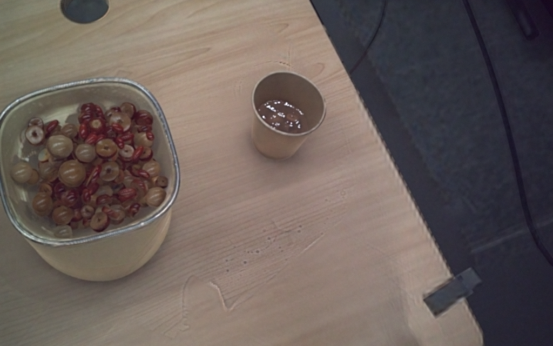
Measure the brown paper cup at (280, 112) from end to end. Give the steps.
True size ≈ 7.1 cm
Edges: (253, 87), (307, 137)
Size in the image = √((307 − 253)² + (137 − 87)²) = 74 px
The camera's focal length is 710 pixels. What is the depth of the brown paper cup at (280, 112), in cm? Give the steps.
Depth = focal length × true size / size in the image = 710 × 7.1 / 74 = 68.1 cm
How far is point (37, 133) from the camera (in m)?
0.60
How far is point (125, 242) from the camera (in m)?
0.59
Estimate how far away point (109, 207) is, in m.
0.58
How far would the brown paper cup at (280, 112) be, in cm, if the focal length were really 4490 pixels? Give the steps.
Depth = focal length × true size / size in the image = 4490 × 7.1 / 74 = 430.8 cm
